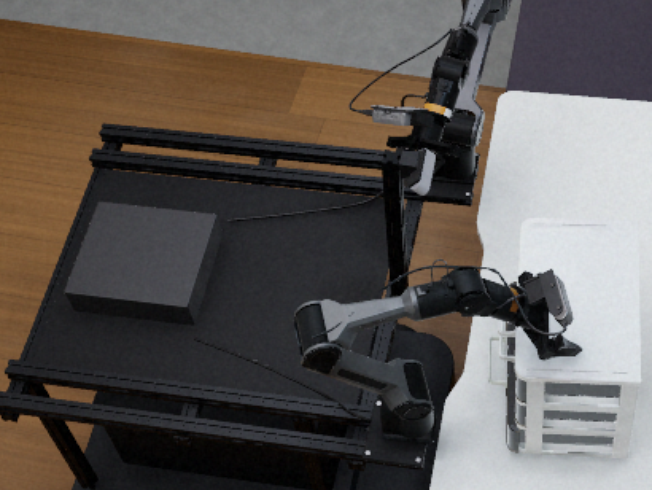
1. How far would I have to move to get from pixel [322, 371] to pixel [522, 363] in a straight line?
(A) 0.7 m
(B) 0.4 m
B
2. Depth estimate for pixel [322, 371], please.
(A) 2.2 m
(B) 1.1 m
A
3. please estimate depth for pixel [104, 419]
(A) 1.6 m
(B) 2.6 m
B
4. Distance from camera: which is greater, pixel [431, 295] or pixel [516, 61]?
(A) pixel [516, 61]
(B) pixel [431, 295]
A
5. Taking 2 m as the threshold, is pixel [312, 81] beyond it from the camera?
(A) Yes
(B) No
A
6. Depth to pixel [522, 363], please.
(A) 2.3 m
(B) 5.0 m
A
